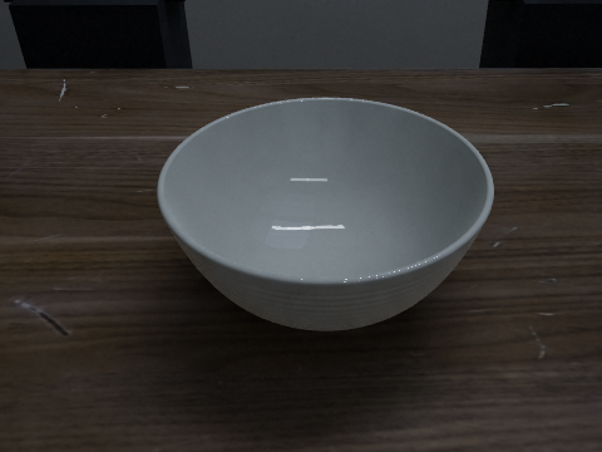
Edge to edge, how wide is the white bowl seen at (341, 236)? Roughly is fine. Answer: 13 cm
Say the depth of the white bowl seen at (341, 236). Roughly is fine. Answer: 34 cm
